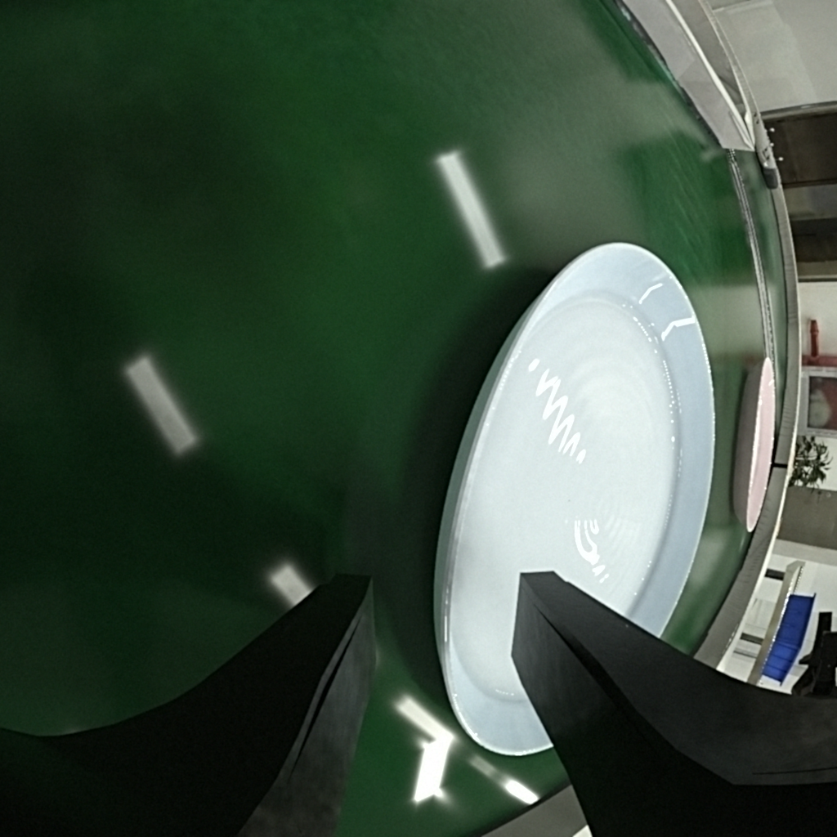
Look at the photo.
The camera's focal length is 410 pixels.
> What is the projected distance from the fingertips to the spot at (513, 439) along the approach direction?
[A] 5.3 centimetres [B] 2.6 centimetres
B
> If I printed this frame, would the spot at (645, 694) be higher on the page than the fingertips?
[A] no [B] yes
A
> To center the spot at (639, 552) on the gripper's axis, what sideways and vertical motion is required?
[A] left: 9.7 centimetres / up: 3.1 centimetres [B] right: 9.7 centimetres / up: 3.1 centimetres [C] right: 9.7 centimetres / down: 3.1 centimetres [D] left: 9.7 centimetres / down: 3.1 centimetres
C
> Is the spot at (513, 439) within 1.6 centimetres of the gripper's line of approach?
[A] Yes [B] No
B
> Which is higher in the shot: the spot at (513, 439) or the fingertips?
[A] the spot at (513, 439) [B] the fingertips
A
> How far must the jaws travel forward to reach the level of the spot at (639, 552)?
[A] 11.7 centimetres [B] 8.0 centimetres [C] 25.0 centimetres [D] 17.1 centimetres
B
